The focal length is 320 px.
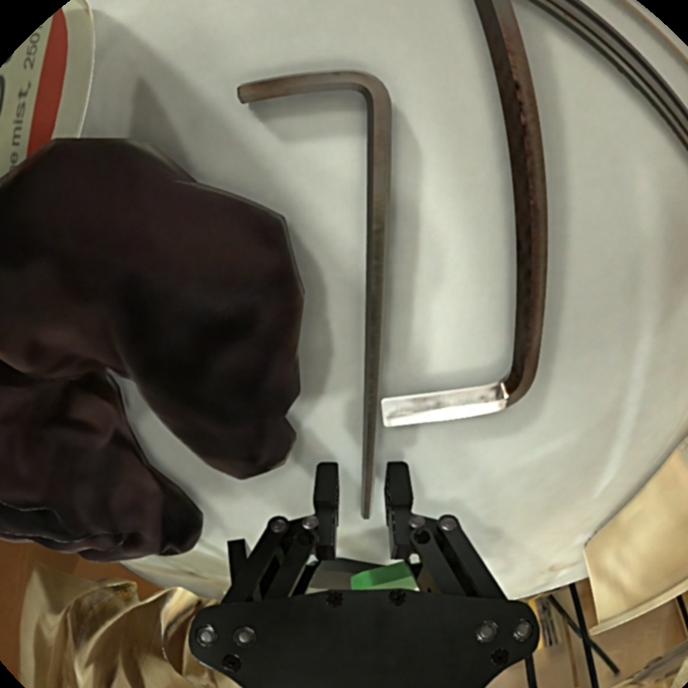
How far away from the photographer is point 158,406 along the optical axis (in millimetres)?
82

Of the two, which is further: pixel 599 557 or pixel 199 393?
pixel 599 557

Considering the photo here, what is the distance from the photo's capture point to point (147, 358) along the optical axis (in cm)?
6.5

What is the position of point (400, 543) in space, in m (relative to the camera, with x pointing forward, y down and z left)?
(0.083, 0.061, -0.017)

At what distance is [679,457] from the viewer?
10.7cm

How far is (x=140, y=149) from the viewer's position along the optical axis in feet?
0.161

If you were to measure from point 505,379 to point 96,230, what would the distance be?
11.2 centimetres

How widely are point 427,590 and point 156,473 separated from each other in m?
0.120

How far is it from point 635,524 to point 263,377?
0.258 metres

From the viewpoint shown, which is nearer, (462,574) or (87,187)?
(87,187)

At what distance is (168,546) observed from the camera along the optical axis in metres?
0.128

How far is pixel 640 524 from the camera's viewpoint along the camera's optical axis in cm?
12.4

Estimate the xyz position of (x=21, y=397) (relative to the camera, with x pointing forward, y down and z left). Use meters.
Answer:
(0.069, 0.016, 0.114)

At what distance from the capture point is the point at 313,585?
170 millimetres

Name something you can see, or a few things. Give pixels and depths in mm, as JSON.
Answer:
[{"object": "dark hex key", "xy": [381, 130], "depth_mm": 55}, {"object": "beige organizer box", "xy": [638, 565], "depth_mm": 110}, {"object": "large brown hex key", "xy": [524, 351], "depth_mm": 77}, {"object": "dark cloth", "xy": [41, 429], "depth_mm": 73}]

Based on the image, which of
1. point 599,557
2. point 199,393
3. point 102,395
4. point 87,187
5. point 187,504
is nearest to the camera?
point 87,187

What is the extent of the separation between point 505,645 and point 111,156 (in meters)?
0.139

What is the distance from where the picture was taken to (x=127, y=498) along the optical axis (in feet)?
0.350
